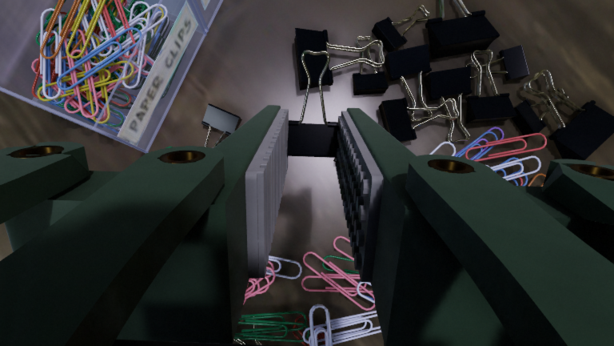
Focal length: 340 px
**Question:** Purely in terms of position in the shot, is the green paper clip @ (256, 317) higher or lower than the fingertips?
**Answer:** lower

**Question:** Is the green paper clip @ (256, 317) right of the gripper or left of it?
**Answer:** left

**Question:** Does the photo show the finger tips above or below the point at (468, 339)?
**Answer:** above

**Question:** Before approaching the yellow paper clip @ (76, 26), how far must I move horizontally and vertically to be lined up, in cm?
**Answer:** left by 11.8, up by 4.2

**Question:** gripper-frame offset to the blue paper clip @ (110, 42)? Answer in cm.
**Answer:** left by 10.1, up by 3.4, forward by 6.4

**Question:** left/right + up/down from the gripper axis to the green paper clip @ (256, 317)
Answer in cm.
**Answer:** left by 2.9, down by 10.2

